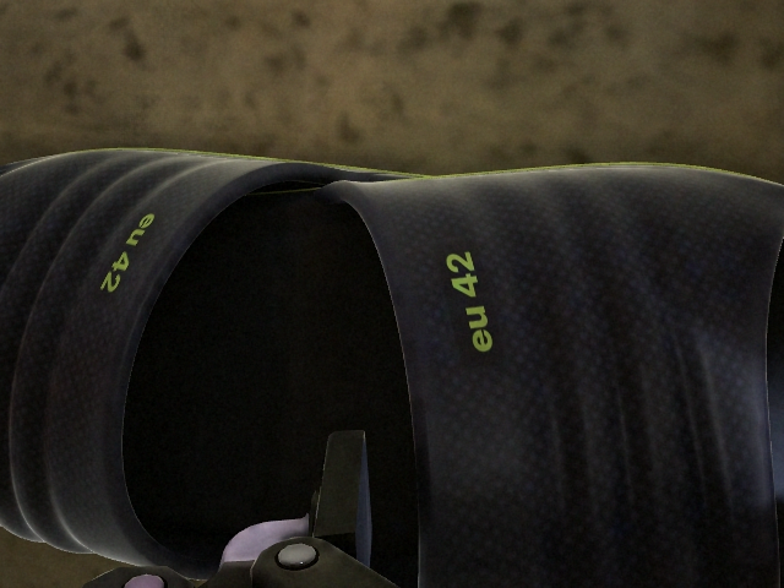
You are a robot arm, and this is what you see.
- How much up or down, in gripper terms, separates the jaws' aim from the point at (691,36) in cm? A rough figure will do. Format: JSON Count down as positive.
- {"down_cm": -8}
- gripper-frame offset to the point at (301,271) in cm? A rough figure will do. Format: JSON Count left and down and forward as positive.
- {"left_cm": 6, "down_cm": -2, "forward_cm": 5}
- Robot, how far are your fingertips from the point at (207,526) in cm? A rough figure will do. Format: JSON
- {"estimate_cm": 10}
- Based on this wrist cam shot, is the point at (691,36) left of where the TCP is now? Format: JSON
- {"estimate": false}
